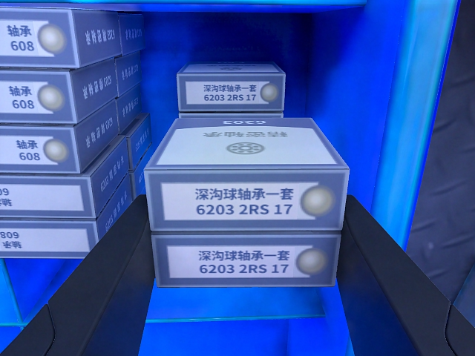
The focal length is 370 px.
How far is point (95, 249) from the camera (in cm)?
7.6
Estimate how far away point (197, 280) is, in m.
0.09
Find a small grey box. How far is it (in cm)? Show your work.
Location: (237, 175)
Endpoints: (143, 174), (348, 174)
Size in the image = 348 - 143 = 205 px
Real size: about 4.5 cm
Distance from the camera = focal length * real size / size in the image = 370 * 4.5 / 205 = 8.1 cm
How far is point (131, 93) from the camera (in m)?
0.18
